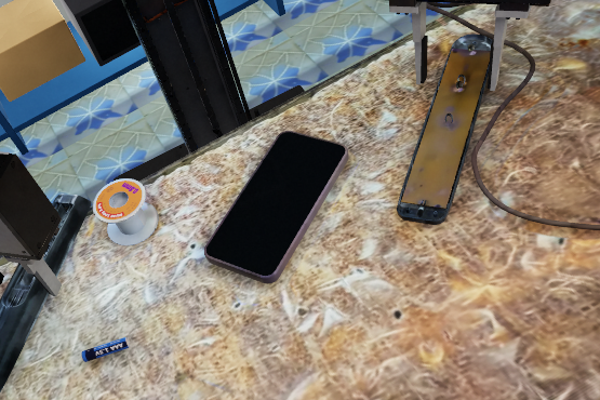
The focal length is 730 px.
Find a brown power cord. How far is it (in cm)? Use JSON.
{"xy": [543, 220], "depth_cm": 60.3}
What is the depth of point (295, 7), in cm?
255.2
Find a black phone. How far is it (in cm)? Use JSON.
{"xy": [252, 224], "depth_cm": 67.6}
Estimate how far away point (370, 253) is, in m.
0.640
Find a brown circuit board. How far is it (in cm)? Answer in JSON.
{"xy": [440, 150], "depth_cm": 67.3}
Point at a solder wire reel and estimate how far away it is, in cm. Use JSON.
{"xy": [141, 220], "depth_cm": 71.4}
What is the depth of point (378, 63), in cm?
77.3
